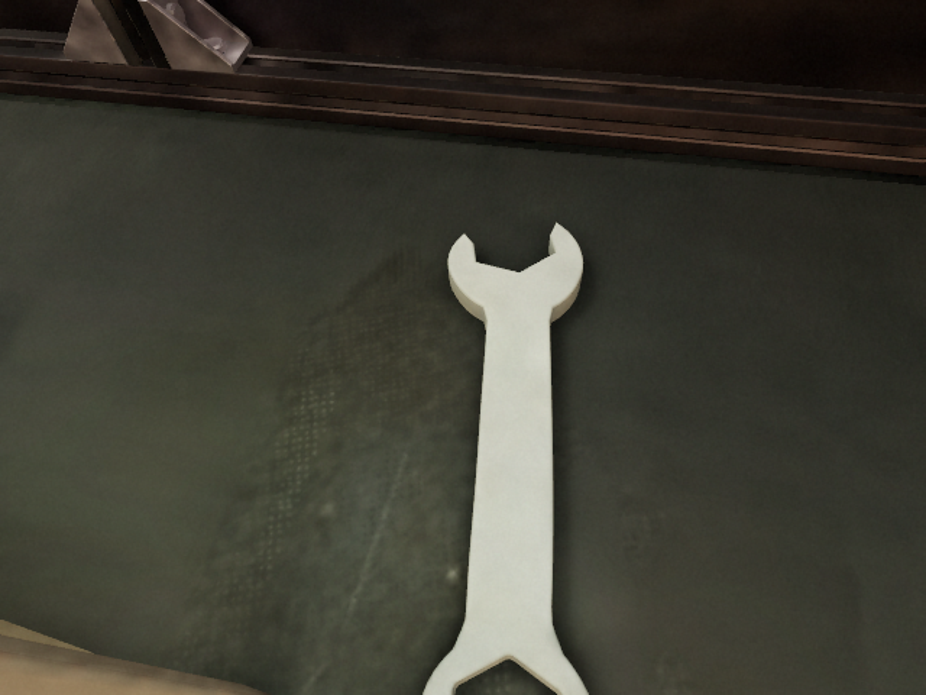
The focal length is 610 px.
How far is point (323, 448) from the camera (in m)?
0.174
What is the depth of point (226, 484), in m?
0.170
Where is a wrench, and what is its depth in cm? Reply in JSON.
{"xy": [517, 390], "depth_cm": 17.0}
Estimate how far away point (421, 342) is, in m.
0.192
